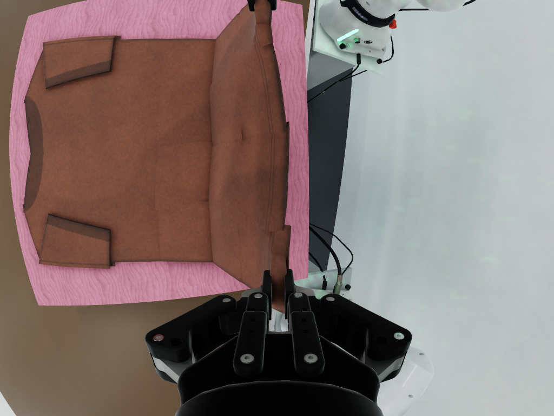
The image puts point <220, 24> at a depth of 0.285 m.
Between point <316, 112> and point <302, 157>, the greater distance from the camera belongs to point <316, 112>.
Judging by eye, point <60, 209> is 0.248 m from the camera.
